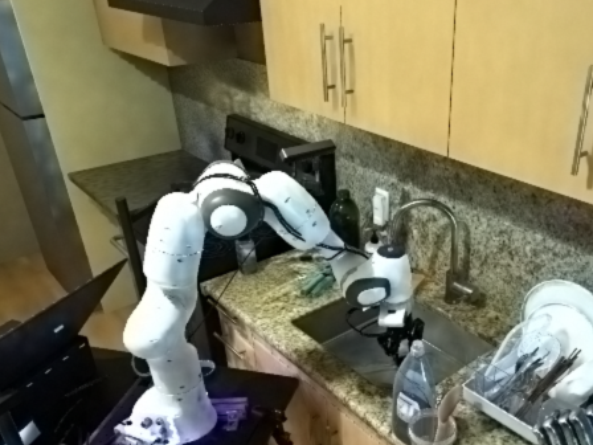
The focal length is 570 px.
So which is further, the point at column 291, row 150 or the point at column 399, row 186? The point at column 399, row 186 sits farther back.
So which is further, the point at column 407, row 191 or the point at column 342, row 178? The point at column 342, row 178 sits farther back.
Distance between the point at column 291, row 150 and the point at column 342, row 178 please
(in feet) Straight line: 2.1 feet.
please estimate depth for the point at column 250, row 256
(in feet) Estimated at 6.8 feet.
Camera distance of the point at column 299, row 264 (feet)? 7.0 feet from the camera.
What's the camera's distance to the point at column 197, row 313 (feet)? About 7.1 feet.
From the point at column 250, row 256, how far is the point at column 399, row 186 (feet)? It's about 1.9 feet.
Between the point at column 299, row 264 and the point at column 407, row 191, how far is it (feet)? 1.6 feet or so.
